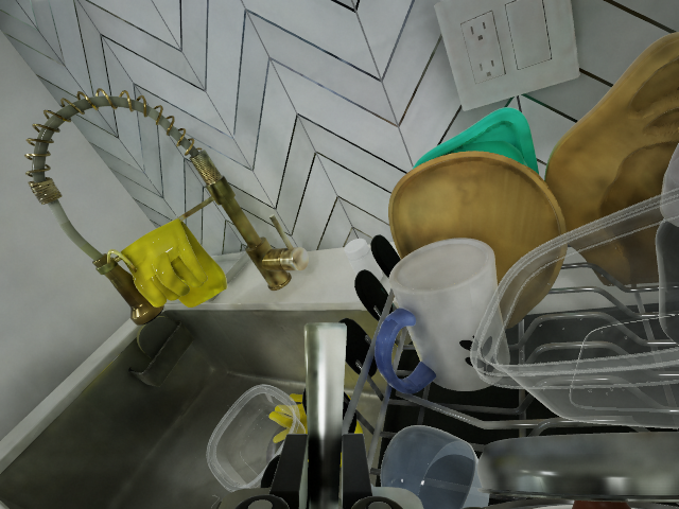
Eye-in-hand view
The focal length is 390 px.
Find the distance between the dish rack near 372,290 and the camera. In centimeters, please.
Somewhere near 37.5 centimeters.
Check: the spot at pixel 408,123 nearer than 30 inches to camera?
Yes.
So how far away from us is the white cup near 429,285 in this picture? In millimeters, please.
It's roughly 290 millimeters from the lens.
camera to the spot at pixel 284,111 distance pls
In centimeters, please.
Around 59.9 centimeters.
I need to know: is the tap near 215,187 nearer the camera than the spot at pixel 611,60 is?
No.
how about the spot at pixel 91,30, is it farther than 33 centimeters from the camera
Yes.
